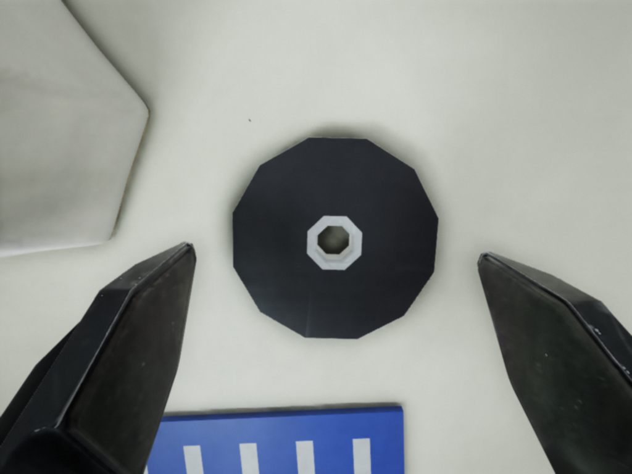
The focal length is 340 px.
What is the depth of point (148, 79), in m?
0.104
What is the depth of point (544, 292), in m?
0.068
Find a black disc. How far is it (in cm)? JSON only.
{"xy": [408, 220], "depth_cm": 9.9}
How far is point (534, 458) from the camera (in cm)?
12.4
